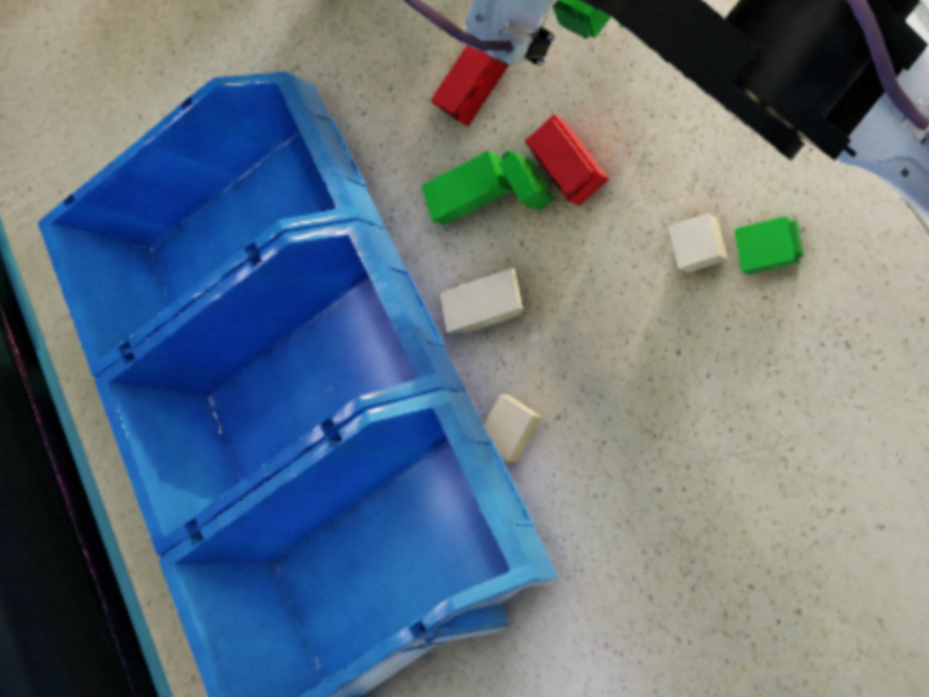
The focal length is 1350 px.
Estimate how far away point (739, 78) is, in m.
0.570
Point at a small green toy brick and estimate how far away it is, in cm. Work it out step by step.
Location: (520, 173)
Endpoints: (509, 151), (542, 209)
Span in pixels = sqrt((542 - 509)**2 + (209 - 151)**2) = 67 px
True span ~ 5.2 cm
Depth = focal length * true span / span in pixels = 1350 * 5.2 / 67 = 104.8 cm
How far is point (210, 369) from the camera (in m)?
1.099
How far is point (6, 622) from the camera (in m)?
1.043
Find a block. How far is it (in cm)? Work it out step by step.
Location: (466, 311)
Endpoints: (474, 281), (489, 325)
Span in pixels = sqrt((489 - 474)**2 + (325 - 281)**2) = 46 px
True span ~ 3.5 cm
Depth = focal length * true span / span in pixels = 1350 * 3.5 / 46 = 102.7 cm
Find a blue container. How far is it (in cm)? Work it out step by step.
Location: (355, 305)
Endpoints: (120, 450), (418, 289)
Span in pixels = sqrt((418 - 120)**2 + (450 - 289)**2) = 339 px
True span ~ 25.2 cm
Depth = focal length * true span / span in pixels = 1350 * 25.2 / 339 = 100.4 cm
